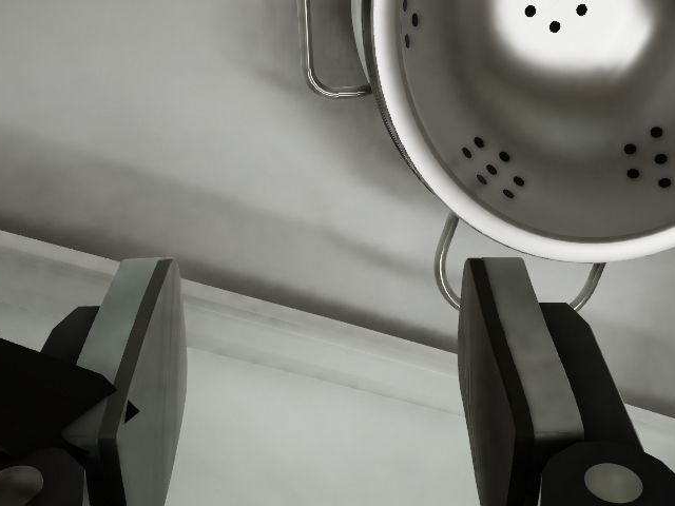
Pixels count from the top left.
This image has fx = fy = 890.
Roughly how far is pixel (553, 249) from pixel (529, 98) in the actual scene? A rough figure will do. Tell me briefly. Around 4 centimetres.
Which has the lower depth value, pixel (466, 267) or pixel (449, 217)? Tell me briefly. Pixel (466, 267), it seems.
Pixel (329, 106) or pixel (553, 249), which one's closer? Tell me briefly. Pixel (553, 249).
